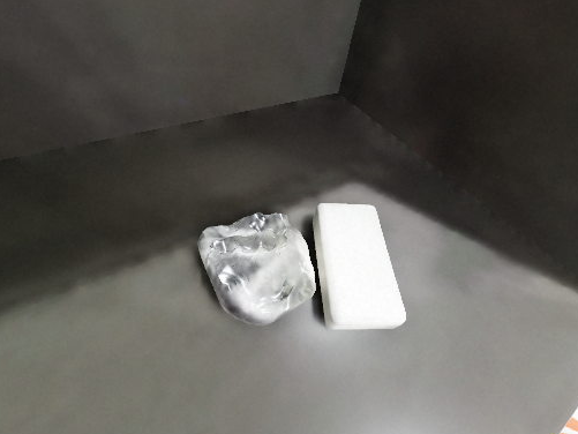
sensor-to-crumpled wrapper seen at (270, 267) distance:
75 mm
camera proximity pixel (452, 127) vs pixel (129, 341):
pixel (129, 341)
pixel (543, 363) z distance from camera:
79 mm
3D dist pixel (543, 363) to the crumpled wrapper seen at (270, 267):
100 mm
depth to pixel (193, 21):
118 mm
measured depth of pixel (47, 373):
66 mm
